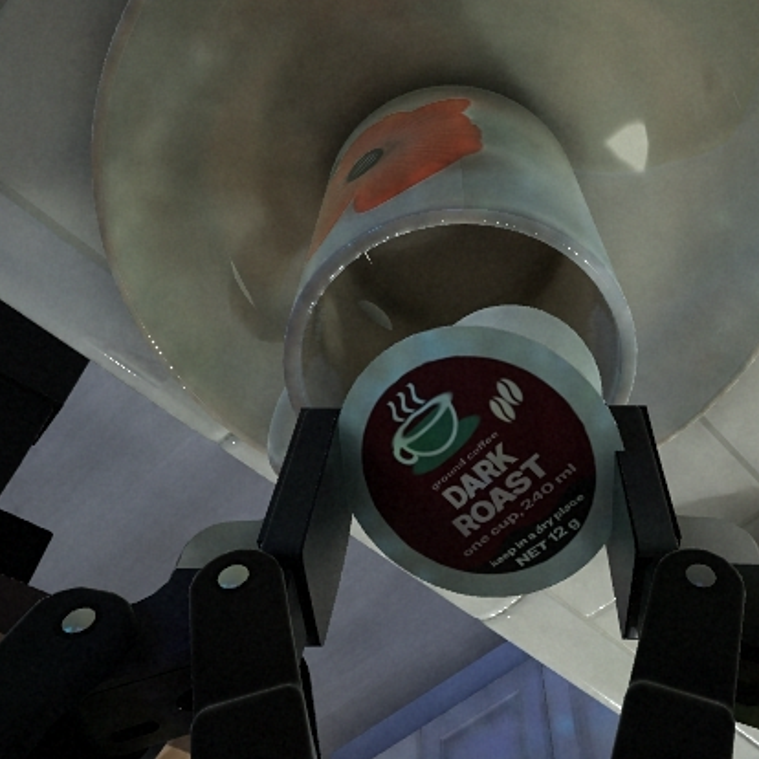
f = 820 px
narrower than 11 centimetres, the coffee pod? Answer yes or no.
yes
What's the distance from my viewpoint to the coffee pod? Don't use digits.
thirteen centimetres
